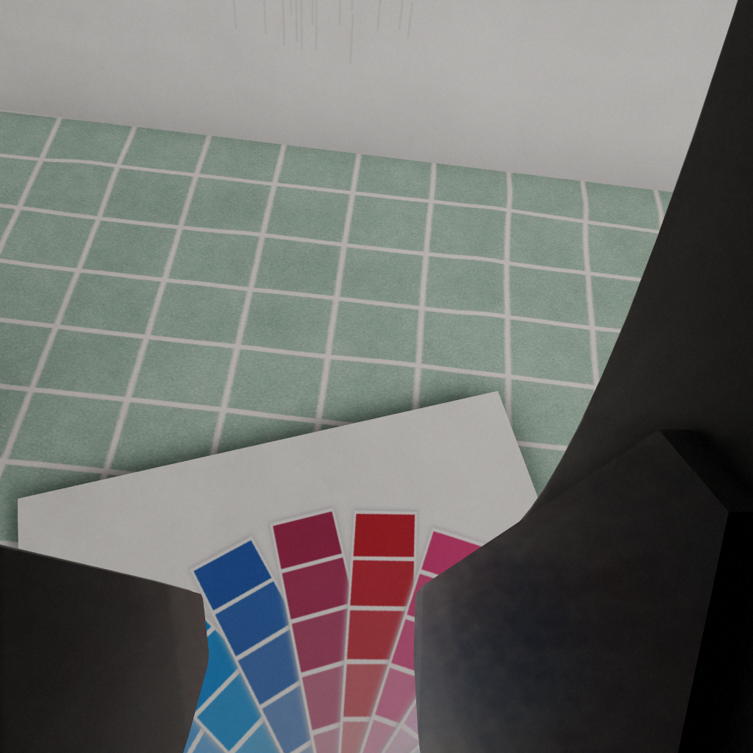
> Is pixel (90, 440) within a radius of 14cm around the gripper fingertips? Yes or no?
no
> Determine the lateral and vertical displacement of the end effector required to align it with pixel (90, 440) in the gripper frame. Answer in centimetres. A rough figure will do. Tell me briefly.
Move the gripper 13cm to the left and 10cm down.
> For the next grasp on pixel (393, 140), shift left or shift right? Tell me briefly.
Right, judging by the image.
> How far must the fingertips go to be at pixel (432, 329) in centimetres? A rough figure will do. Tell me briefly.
Around 32cm to pixel (432, 329).
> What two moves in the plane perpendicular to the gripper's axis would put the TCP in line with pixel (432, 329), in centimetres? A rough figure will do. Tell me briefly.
Shift 4cm to the right and 7cm down.
